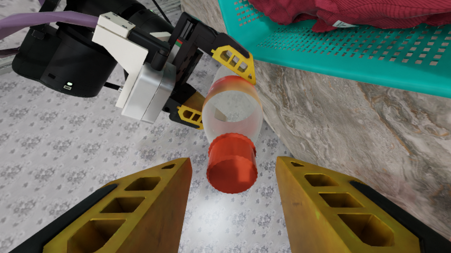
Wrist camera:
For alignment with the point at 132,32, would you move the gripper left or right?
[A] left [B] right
A

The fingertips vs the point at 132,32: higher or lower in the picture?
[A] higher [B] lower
B

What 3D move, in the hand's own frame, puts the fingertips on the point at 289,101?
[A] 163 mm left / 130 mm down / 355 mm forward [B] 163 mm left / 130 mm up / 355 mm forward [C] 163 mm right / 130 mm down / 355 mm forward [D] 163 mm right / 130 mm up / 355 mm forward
C

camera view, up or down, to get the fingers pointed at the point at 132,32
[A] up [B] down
A

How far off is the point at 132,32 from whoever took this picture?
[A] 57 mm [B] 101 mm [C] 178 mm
B

